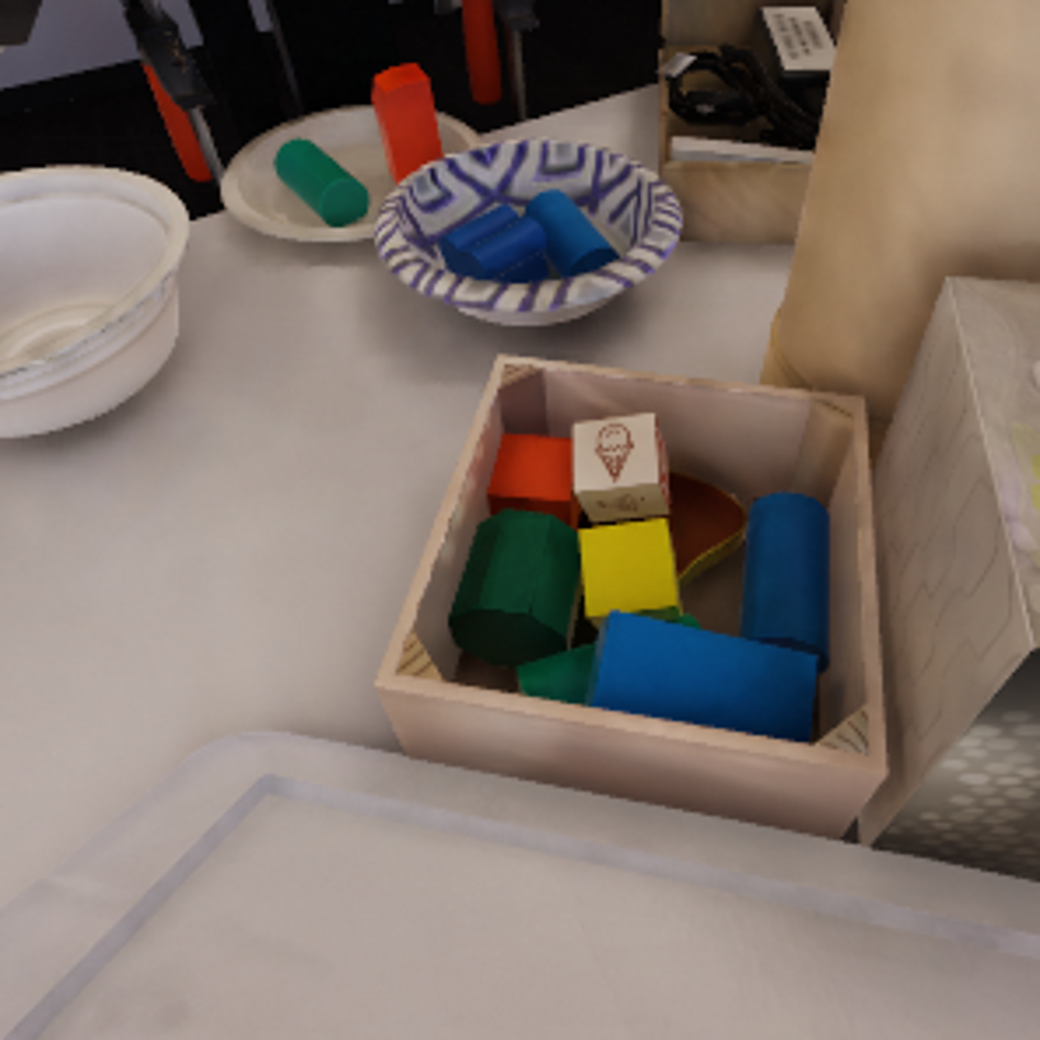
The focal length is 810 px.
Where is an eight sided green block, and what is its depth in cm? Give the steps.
Position in the image: (505, 625)
Edges: (503, 664), (533, 511)
Apparent size = √((533 - 503)² + (664 - 511)²) = 156 px
Physical size ≈ 5.2 cm
Distance from the camera = focal length · physical size / apparent size = 810 · 5.2 / 156 = 27.0 cm
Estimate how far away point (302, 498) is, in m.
0.332
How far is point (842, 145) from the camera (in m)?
0.240
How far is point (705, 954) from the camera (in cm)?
19.4
